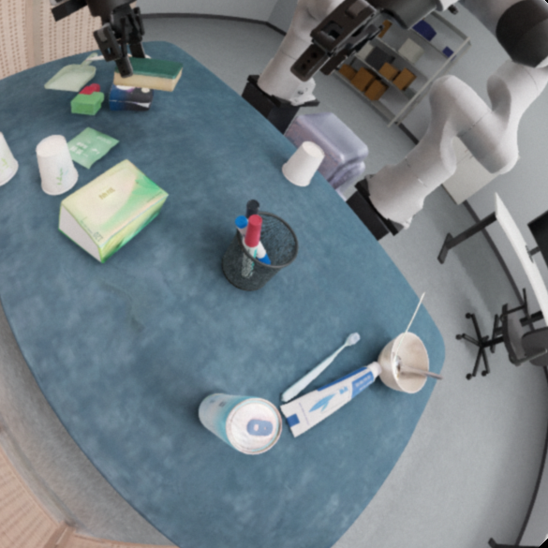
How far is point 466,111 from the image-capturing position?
1.243ft

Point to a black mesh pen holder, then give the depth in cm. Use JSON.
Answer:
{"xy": [238, 248], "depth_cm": 35.0}

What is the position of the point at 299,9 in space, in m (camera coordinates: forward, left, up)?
(0.484, -0.079, 0.728)

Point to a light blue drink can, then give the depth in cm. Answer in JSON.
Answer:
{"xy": [225, 420], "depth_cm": 20.8}

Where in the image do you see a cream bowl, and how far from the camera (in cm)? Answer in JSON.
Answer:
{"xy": [411, 381], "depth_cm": 45.3}

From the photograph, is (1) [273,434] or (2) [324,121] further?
(2) [324,121]

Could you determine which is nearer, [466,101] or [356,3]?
[356,3]

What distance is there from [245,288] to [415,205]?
0.49m

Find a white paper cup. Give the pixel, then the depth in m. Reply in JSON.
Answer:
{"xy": [4, 162], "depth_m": 0.266}

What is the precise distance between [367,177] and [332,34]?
547mm

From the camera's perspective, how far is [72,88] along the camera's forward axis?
424 mm

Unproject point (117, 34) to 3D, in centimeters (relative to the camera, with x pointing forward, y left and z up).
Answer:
(23.1, 22.5, 35.2)

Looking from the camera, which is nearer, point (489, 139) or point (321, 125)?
point (489, 139)

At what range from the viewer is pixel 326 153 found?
679 mm

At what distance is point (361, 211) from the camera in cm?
68.7

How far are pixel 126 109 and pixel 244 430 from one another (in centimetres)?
64.1

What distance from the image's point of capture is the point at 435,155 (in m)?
0.48

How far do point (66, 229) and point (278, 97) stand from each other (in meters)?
0.69

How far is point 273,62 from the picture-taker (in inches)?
24.68

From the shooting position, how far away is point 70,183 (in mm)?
345

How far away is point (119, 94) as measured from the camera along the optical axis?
0.42 meters
